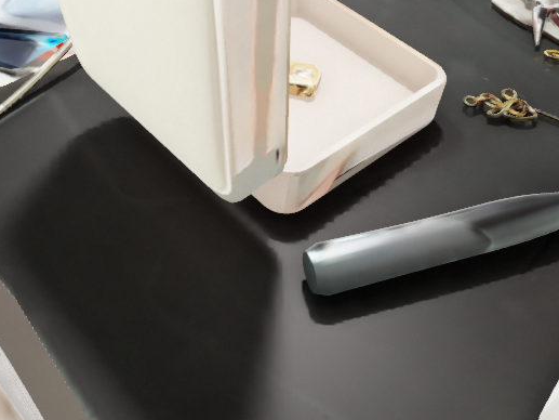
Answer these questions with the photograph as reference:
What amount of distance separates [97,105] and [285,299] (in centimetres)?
12.4

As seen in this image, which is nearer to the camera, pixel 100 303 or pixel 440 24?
pixel 100 303

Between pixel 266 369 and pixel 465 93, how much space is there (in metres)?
0.169

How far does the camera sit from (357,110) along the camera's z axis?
0.850 feet

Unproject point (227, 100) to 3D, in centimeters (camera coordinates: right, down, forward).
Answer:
(-1.4, -2.9, 15.9)

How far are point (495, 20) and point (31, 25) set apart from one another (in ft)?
0.777

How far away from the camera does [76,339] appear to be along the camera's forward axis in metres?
0.194

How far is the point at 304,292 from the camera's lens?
210mm

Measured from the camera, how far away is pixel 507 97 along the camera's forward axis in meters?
0.278

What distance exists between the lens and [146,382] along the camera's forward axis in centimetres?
18.6

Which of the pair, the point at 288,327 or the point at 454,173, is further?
the point at 454,173

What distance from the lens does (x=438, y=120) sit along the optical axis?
27.2cm

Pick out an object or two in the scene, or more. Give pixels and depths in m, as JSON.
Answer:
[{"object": "tangled necklace", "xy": [507, 108], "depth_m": 0.271}]

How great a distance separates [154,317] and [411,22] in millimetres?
212

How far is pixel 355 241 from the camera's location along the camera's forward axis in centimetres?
20.2

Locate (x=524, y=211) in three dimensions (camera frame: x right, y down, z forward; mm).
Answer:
(87, 1, 215)

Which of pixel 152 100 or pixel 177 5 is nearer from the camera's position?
pixel 177 5

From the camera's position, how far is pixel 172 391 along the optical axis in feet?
0.607
